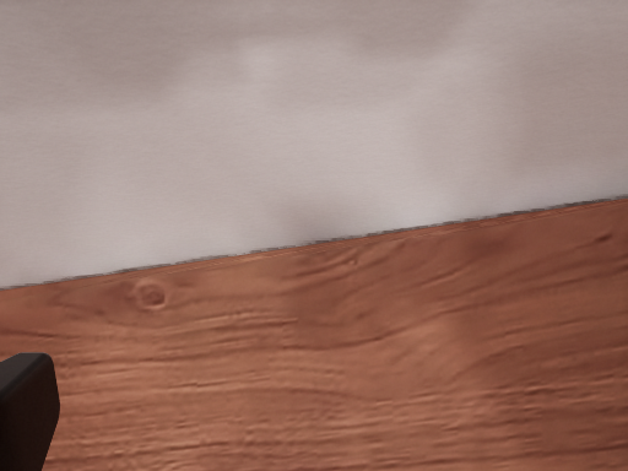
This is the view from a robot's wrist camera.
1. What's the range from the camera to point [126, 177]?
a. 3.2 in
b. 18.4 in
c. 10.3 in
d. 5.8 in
c.
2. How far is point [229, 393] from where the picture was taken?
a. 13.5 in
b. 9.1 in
a.
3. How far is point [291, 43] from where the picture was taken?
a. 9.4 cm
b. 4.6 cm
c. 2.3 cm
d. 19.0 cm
d.
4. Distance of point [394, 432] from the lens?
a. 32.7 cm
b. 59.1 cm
a.
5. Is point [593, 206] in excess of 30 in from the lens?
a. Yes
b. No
b.
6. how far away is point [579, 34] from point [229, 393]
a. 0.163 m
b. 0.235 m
b.
